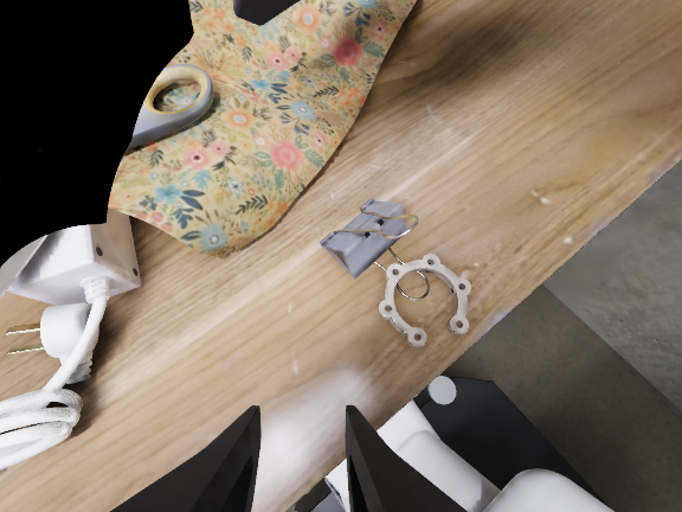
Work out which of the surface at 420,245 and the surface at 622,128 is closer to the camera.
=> the surface at 420,245
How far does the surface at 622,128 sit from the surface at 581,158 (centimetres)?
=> approx. 4.6 centimetres
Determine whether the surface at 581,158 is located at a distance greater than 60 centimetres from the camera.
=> no
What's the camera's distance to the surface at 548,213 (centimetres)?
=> approx. 24.7 centimetres
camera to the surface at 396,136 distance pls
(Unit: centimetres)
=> approx. 26.9 centimetres
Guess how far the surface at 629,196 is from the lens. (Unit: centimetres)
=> approx. 25.3 centimetres
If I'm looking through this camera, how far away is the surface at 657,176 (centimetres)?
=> approx. 26.0 centimetres
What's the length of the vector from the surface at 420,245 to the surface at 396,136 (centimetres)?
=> approx. 9.4 centimetres
